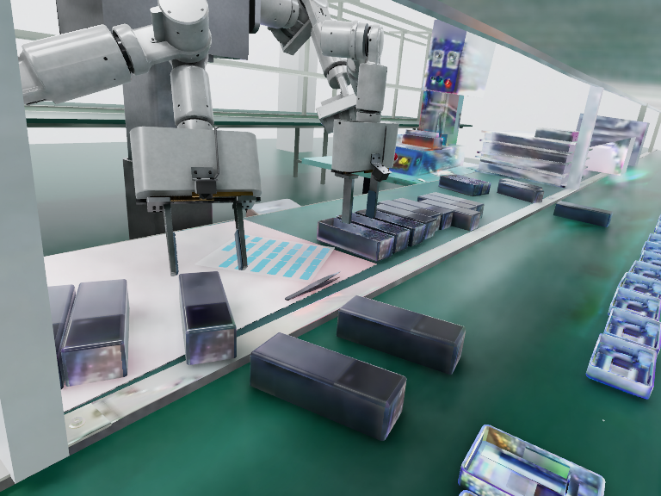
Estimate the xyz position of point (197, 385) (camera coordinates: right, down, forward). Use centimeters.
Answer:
(-14.2, 14.8, 48.5)

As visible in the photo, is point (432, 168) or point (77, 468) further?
point (432, 168)

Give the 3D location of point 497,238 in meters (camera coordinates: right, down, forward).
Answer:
(0.434, -0.025, 1.106)

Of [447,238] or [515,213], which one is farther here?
[515,213]

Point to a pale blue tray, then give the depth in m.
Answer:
(651, 339), 0.639 m

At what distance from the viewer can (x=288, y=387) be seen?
1.529ft

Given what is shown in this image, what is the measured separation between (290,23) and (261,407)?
98.7 cm

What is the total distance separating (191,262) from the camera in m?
0.78

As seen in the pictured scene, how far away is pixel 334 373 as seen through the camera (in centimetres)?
45.2

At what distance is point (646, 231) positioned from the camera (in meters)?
1.30

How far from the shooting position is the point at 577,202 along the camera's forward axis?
5.370ft

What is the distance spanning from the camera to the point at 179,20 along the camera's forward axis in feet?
1.85

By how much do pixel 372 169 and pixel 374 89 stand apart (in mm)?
144

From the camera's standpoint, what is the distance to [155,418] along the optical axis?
442 millimetres

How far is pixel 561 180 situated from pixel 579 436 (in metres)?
1.69

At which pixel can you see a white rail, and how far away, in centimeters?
(150,396), 45.5 centimeters

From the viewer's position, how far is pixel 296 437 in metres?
0.43

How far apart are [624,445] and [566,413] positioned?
60mm

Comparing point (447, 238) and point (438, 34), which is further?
point (438, 34)
